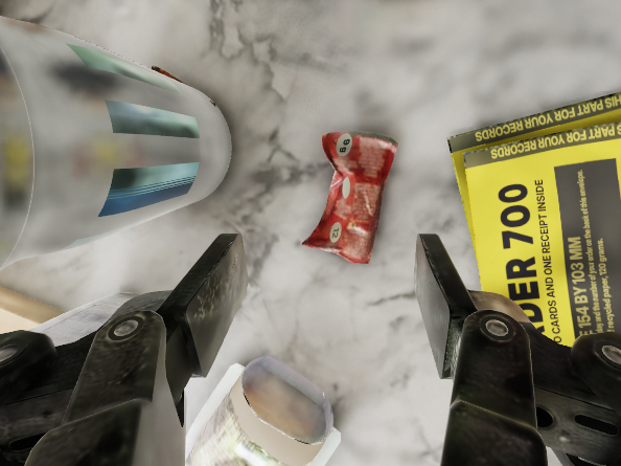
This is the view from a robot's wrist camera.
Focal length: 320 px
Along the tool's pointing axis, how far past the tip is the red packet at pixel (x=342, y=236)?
41 mm
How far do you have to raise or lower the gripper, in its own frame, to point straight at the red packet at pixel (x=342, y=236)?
17 mm down
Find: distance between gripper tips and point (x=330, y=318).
83 mm
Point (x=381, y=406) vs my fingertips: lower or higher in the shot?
Lower
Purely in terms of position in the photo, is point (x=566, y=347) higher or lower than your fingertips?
Lower
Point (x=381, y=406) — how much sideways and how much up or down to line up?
23 mm to the right, 118 mm down
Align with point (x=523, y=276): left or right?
Right
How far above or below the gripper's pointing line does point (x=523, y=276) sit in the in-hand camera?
36 mm down
